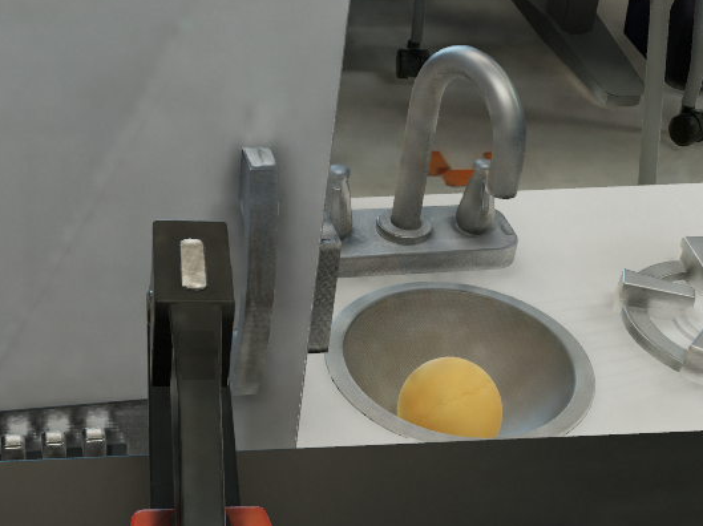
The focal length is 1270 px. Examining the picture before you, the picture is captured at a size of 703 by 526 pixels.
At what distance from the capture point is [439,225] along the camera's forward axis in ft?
2.843

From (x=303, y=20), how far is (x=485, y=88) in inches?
10.20

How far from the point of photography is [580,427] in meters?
0.732

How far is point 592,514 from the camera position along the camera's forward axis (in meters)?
0.289

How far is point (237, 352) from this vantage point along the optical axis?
21.93 inches

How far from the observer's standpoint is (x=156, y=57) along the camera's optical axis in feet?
1.612

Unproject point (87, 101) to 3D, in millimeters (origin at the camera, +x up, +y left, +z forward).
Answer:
(64, 104, 494)

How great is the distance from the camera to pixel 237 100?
0.511 m

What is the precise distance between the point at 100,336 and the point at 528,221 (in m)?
0.432

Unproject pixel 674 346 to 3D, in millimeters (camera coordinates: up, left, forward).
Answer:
(-52, -200, 796)

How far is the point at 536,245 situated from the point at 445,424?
0.188m

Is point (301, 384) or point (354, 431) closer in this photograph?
point (301, 384)

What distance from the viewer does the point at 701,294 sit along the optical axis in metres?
0.850

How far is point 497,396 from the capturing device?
0.777 meters

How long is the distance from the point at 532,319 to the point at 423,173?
117mm

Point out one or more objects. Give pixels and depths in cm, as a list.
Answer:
- toy tap knob [472, 206]: 84.9 cm
